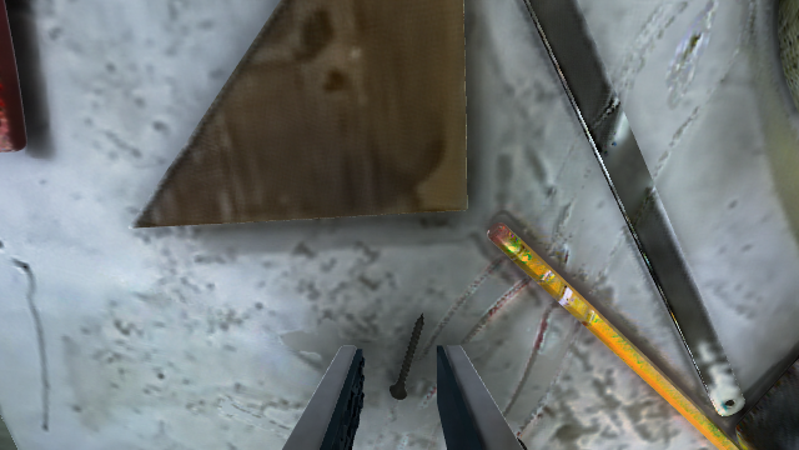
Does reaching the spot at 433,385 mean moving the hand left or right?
Right, as far as I can tell.
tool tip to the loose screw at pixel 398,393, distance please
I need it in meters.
0.023 meters.
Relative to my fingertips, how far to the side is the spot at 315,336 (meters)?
It comes to 0.036 meters left.
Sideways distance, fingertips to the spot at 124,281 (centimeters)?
Close to 10.7 centimeters left.
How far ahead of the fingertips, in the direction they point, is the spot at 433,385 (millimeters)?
The spot at 433,385: 24 millimeters.
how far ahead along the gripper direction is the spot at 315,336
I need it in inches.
0.6 inches ahead.
